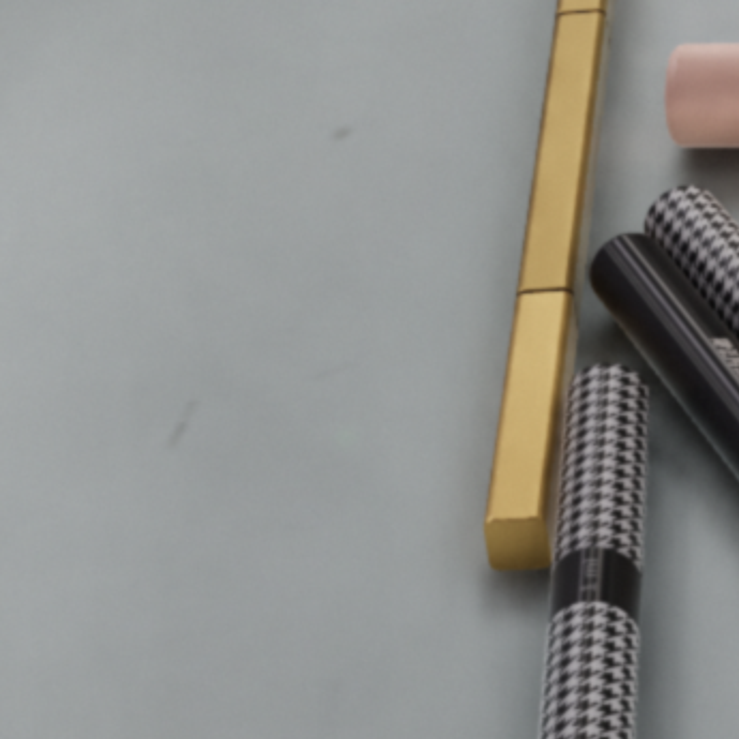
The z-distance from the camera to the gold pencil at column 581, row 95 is four hundred seventy-nine millimetres.
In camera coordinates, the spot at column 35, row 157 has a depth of five hundred two millimetres.
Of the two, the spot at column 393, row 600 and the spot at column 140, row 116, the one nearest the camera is the spot at column 393, row 600.
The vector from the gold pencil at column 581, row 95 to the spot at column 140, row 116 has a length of sixty-four millimetres.
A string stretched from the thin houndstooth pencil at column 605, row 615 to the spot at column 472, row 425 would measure fifty-five millimetres.
